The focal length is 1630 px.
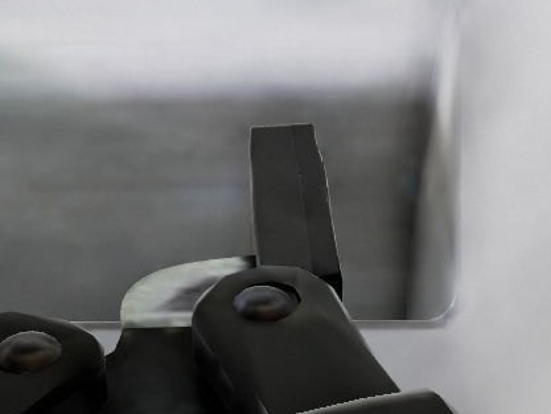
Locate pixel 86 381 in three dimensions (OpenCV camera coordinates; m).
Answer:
(-0.014, 0.013, 0.120)

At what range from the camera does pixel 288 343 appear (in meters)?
0.122

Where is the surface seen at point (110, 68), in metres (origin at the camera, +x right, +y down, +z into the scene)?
(-0.021, -0.018, 0.208)

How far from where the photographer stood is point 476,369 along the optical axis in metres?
0.189

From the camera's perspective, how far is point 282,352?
121mm

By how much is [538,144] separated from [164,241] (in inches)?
2.01

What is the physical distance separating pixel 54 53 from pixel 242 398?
9.9 centimetres

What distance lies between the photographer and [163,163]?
215 millimetres

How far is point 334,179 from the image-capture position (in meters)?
0.219

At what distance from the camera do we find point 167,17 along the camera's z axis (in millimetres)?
204

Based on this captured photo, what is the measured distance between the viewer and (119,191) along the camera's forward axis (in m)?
0.215

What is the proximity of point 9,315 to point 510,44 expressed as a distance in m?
0.094

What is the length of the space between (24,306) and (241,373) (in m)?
0.098

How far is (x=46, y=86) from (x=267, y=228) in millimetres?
71

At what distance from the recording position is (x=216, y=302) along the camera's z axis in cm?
12.8

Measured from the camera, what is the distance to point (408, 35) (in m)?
0.210

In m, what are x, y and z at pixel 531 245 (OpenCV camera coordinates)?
(0.030, 0.005, 0.194)

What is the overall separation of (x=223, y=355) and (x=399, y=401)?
0.019 m
